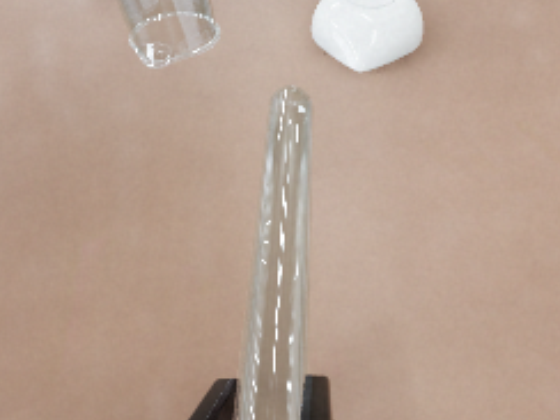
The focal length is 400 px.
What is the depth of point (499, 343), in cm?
14.4
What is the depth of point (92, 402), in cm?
13.2
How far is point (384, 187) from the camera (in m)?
0.183
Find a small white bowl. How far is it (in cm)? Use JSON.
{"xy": [350, 14], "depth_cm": 22.3}
